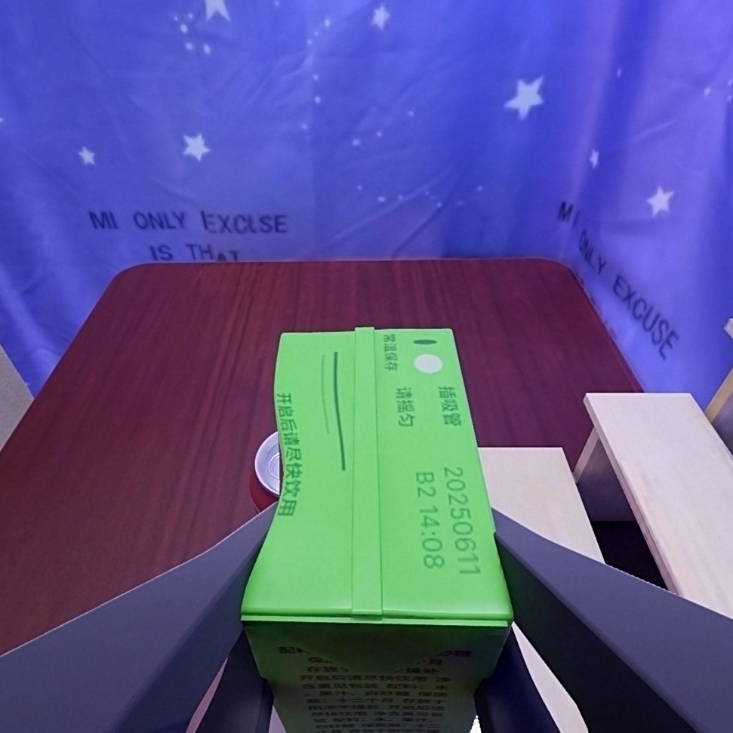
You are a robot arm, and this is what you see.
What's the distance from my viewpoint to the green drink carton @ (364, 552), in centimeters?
7.4
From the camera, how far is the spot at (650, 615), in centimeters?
5.0
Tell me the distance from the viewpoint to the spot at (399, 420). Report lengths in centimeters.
9.4
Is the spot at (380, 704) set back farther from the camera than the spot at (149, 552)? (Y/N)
N
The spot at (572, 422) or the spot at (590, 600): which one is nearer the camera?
spot at (590, 600)
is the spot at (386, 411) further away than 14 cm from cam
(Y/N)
N
